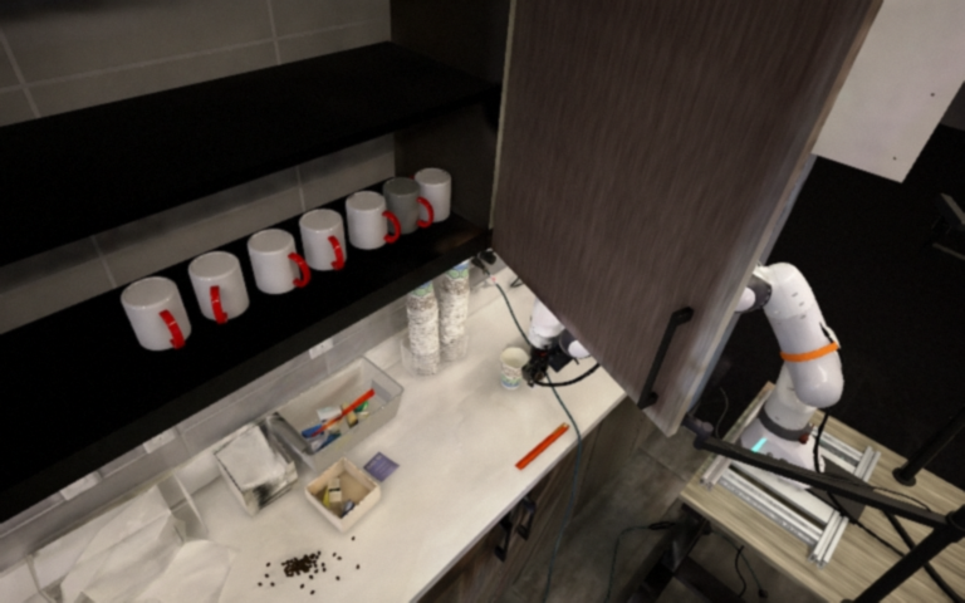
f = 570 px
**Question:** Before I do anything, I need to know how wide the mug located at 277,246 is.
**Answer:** 0.09 m.

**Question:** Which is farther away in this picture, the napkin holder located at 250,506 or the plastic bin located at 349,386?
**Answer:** The plastic bin.

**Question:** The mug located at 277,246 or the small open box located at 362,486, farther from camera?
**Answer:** The small open box.

